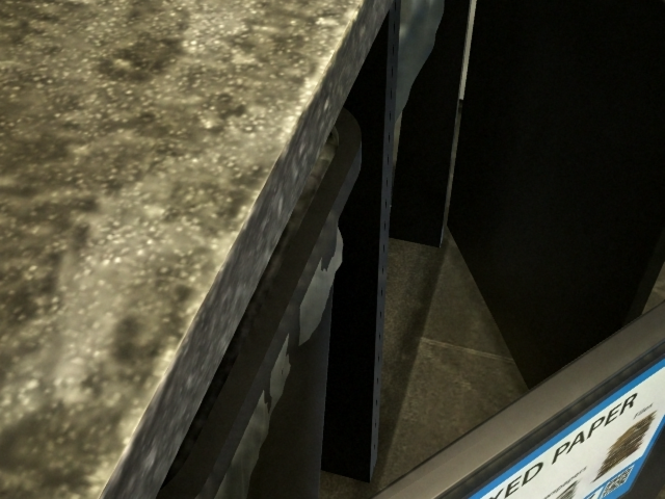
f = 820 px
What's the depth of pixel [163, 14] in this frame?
About 35.1 centimetres.
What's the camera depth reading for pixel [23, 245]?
It's roughly 26.1 centimetres from the lens.
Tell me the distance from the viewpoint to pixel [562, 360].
103.0 centimetres, roughly.
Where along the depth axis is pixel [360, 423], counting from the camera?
It's 101.9 centimetres away.
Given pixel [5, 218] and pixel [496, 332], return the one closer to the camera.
It looks like pixel [5, 218] is nearer.
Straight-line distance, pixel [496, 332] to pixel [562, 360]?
Somewhere around 26.9 centimetres.
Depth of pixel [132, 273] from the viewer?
25.2 centimetres or so.
